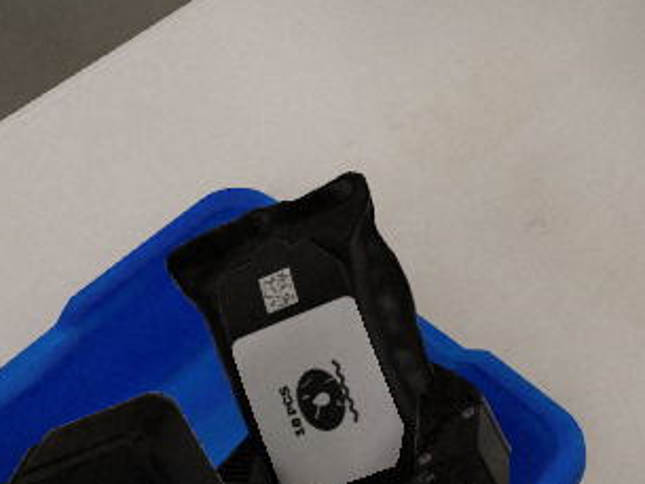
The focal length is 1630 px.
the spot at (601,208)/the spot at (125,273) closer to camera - The spot at (125,273).
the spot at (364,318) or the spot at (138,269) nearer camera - The spot at (364,318).
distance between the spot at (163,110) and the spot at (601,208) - 26.2 centimetres.
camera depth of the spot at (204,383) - 84.8 centimetres.
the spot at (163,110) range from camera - 97.1 centimetres.
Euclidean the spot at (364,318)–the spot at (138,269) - 23.6 centimetres.
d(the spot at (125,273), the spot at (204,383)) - 8.6 centimetres.
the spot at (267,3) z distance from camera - 103.0 centimetres.
